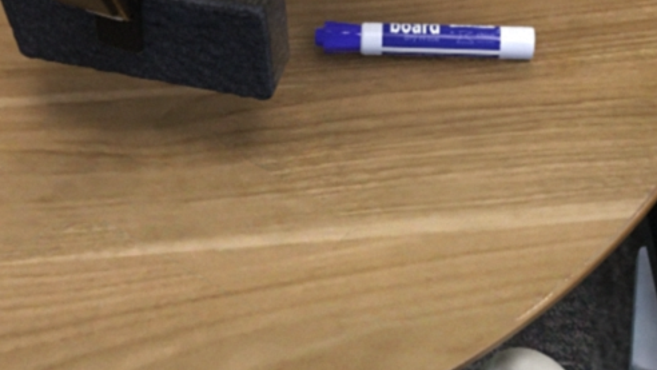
<question>depth of the grey block seen at (198, 44)
A: 40.9 centimeters
B: 76.0 centimeters</question>
<answer>A</answer>
<question>If you measured straight from point (464, 110) to the blue marker seen at (464, 40) with a ruler, what would you get?
A: 4.1 centimeters
B: 7.7 centimeters
C: 14.1 centimeters
D: 26.1 centimeters</question>
<answer>A</answer>
<question>how about point (150, 35), is it farther than 70 centimeters from the camera
A: No
B: Yes</question>
<answer>A</answer>
<question>At what distance from the camera does point (598, 273) appear?
A: 251.6 centimeters
B: 483.5 centimeters
C: 130.9 centimeters
D: 68.1 centimeters</question>
<answer>C</answer>
<question>Tell me the distance from the viewpoint to point (212, 182).
A: 21.5 centimeters
B: 72.0 centimeters
C: 48.1 centimeters
D: 32.1 centimeters</question>
<answer>C</answer>
<question>Estimate the distance between the camera and the blue marker seen at (464, 40).
A: 52.3 centimeters
B: 89.0 centimeters</question>
<answer>A</answer>
<question>Work out how far point (275, 134) is from the camera's viewpoint.
A: 92.8 centimeters
B: 50.1 centimeters</question>
<answer>B</answer>
